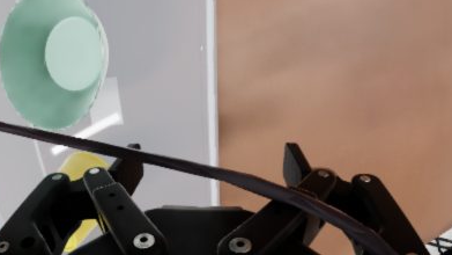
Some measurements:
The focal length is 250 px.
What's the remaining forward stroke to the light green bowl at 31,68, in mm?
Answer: 54 millimetres
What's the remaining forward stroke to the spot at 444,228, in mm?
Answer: 75 millimetres
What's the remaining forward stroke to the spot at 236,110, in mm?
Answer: 75 millimetres
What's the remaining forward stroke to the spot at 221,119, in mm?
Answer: 76 millimetres
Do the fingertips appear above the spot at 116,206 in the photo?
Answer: Yes
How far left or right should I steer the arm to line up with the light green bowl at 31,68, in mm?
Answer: Left 183 millimetres
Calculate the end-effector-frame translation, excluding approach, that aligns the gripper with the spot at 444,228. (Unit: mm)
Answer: Right 377 millimetres, down 193 millimetres
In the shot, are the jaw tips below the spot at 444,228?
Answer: No
